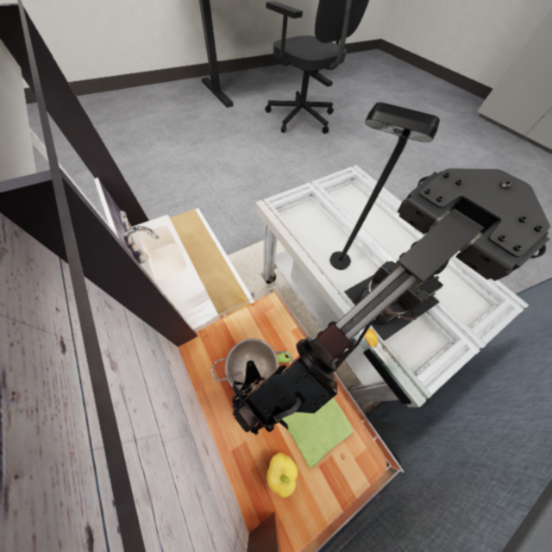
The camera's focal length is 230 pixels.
Q1. how far away is the surface at <65, 89> from the camera in this shot
No need to be exact. Tell me briefly.
A1. It's 43 centimetres away.

Q2. Please verify whether the lens is less than 20 centimetres from the yellow bell pepper at <277, 479>. Write 1 for yes and 0 for no.
A2. 0

Q3. Compute the depth of the surface at <223, 171> in camera coordinates. No need to be exact. Tell me briefly.
A3. Looks like 162 centimetres.

Q4. How far off is the surface at <335, 354> from whoever took this picture? No need to be exact. Tell me briefly.
A4. Around 21 centimetres.

Q5. What depth would a depth sensor at the camera report for the surface at <30, 516>? No need to be exact. Tell me briefly.
A5. That's 9 centimetres.

